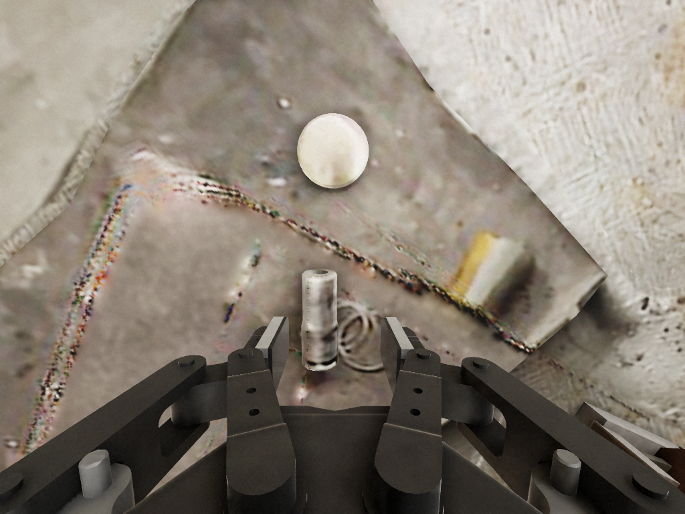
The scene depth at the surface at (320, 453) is 0.068 metres.
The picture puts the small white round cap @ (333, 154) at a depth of 0.170 metres.
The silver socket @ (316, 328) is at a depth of 0.178 metres.
